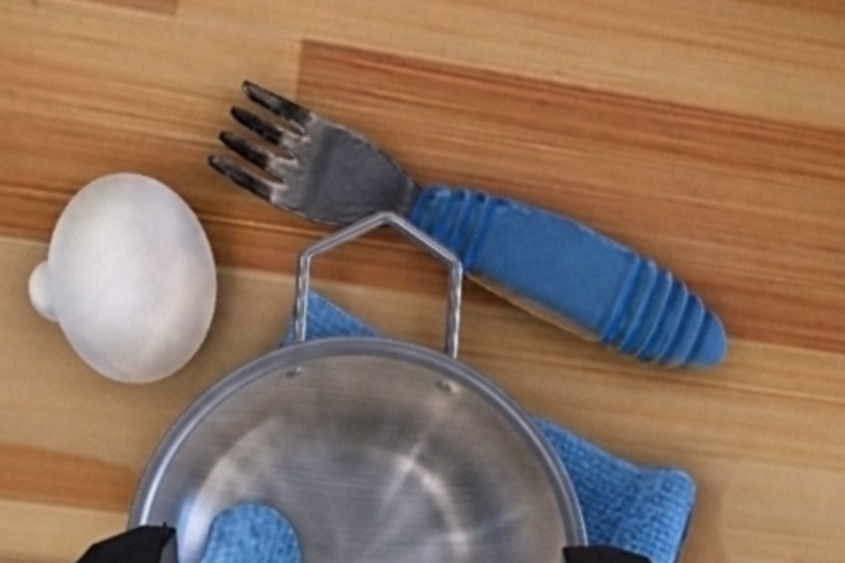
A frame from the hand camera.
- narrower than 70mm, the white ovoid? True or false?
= true
